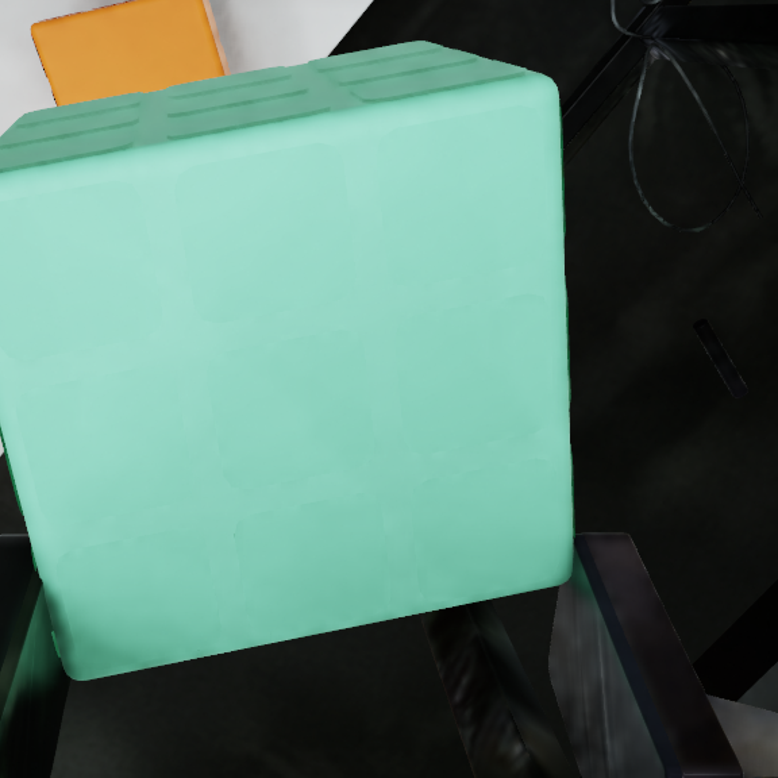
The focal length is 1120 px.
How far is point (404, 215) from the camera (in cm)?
10.8
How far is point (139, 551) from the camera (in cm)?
11.9
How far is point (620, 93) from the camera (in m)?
1.06
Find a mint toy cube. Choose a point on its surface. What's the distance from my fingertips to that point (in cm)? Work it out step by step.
Where the fingertips would meet: pixel (311, 575), depth ≈ 13.9 cm
Mint toy cube: pixel (382, 264), depth ≈ 11.0 cm
Ahead = object depth - fingertip depth = 11.0 - 13.9 = -2.9 cm
Right of the fingertips ≈ 0.6 cm
Down from the fingertips ≈ -3.5 cm
Straight-line distance = √(ahead² + right² + down²) = √((-2.9)² + 0.6² + (-3.5)²) = 4.6 cm
